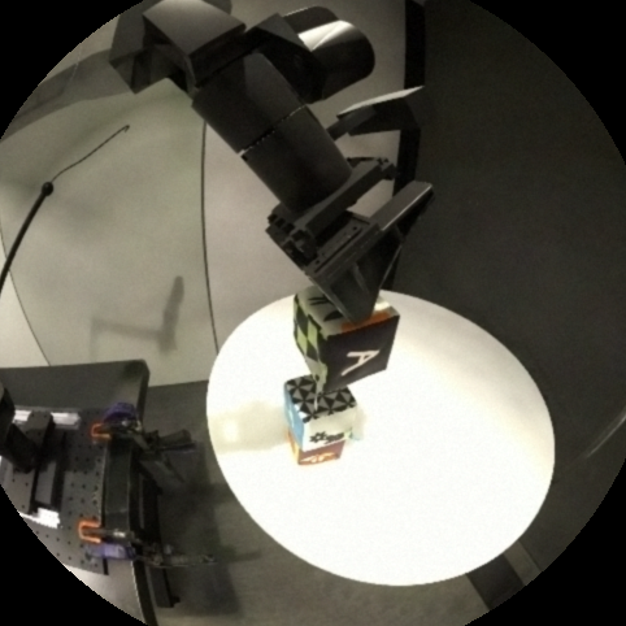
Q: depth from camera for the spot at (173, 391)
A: about 1257 millimeters
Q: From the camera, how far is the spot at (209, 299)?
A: about 1129 millimeters
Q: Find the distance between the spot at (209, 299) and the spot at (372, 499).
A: about 1091 millimeters
